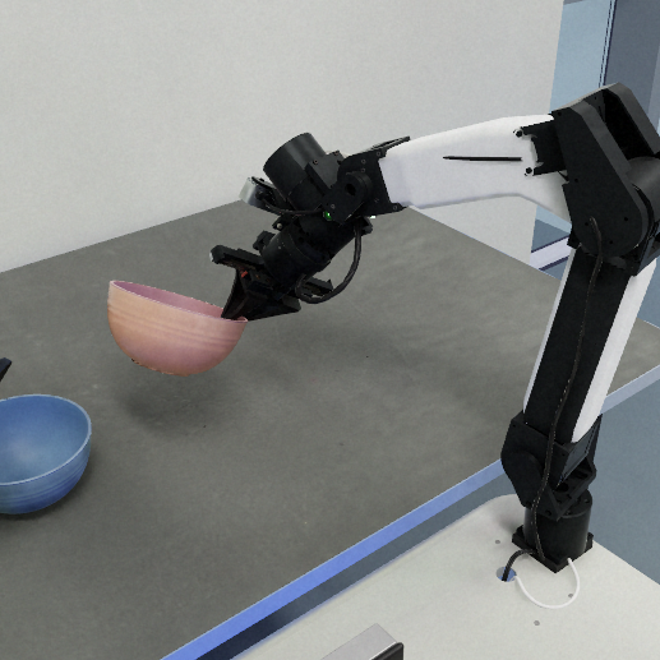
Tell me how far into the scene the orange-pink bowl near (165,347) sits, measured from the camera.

35.1 inches

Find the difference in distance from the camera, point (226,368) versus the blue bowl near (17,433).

6.5 inches

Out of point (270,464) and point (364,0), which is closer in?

point (270,464)

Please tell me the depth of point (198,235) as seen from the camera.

59.0 inches

